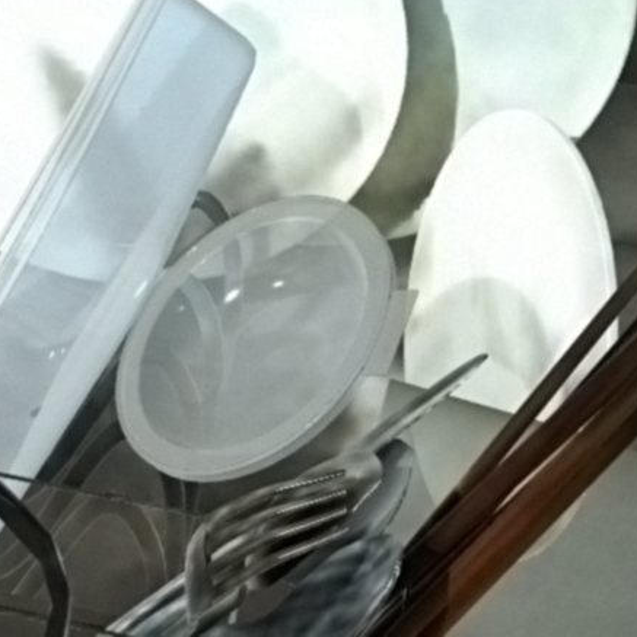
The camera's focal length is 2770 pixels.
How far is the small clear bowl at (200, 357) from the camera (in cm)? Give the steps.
Real size: about 9.6 cm
Edge pixels: (131, 447), (380, 231)
Size in pixels = sqrt((380 - 131)^2 + (447 - 231)^2) = 330 px
Distance from the camera = focal length * real size / size in pixels = 2770 * 9.6 / 330 = 80.6 cm
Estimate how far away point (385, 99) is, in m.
0.975
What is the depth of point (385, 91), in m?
0.975
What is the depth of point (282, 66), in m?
0.989
